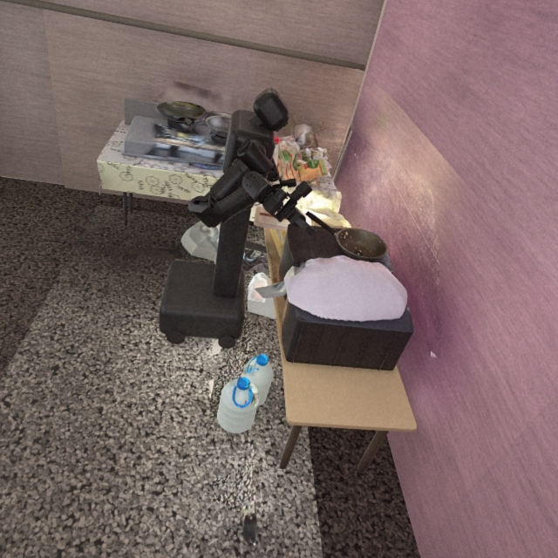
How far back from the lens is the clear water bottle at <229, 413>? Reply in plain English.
In this image, the depth of the clear water bottle at <229, 413> is roughly 1.96 m.
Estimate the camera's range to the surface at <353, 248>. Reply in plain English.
The depth of the surface at <353, 248> is 2.14 m.
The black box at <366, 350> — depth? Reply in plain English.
As far as I can tell, the black box at <366, 350> is 1.79 m from the camera.
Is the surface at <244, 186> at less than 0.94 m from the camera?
no
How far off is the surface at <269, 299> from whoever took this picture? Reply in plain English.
In this image, the depth of the surface at <269, 299> is roughly 2.67 m.
